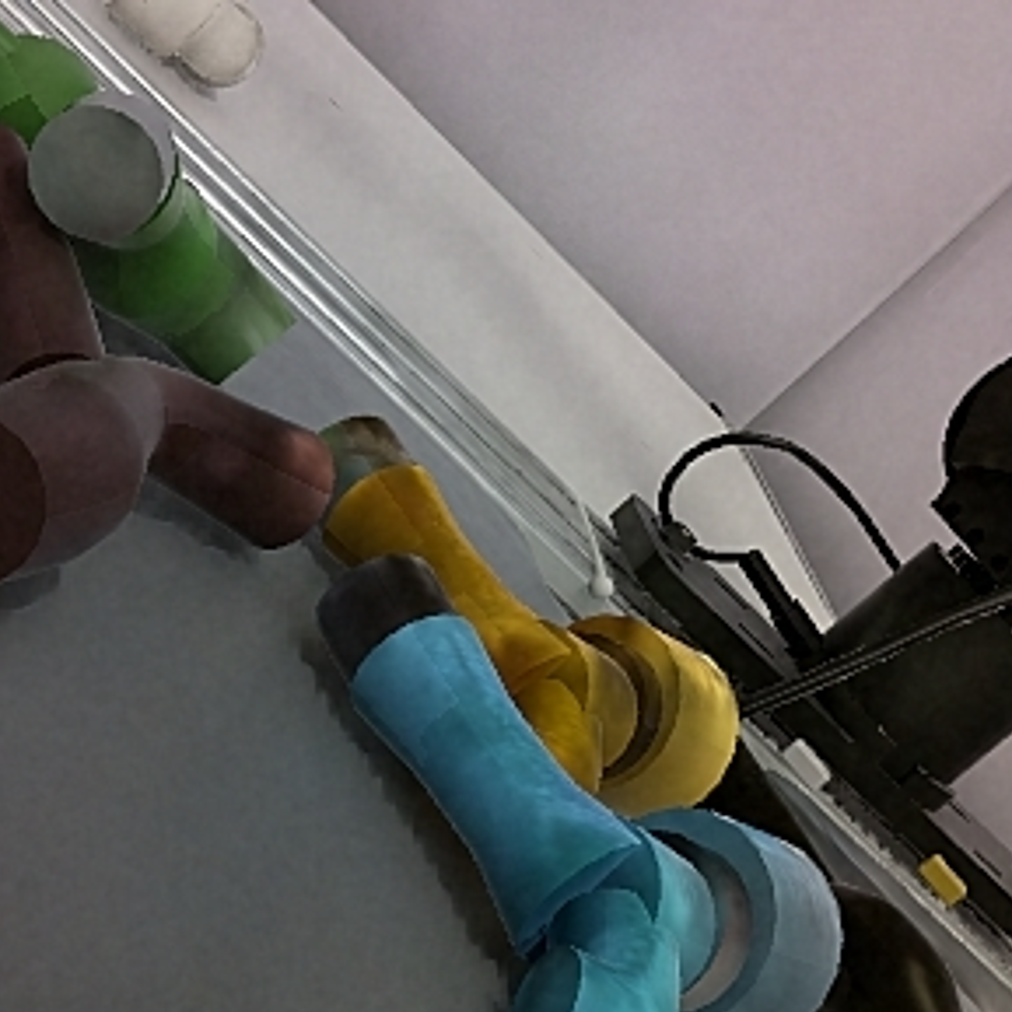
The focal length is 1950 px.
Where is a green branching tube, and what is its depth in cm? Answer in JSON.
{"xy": [131, 176], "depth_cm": 31.5}
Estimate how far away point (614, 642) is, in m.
0.379
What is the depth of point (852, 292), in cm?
140.3
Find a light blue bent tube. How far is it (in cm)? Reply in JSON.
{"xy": [579, 884], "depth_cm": 30.2}
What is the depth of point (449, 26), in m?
1.337
